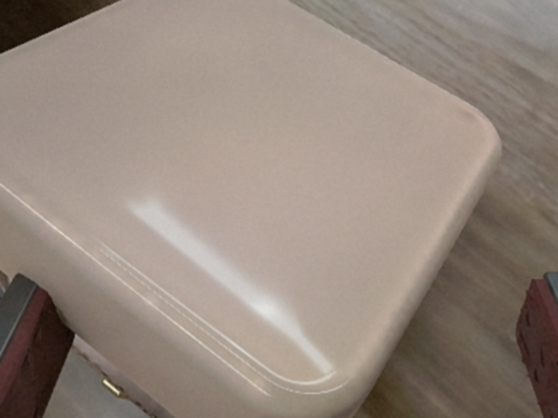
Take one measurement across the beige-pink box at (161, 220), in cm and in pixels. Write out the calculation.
Physical span ≈ 10.4 cm
Edges: (82, 358), (288, 0)
Span in the image = √((288 − 82)² + (358 − 0)²) = 413 px
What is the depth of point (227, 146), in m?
0.114
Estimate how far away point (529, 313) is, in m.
0.110
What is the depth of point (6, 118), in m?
0.106
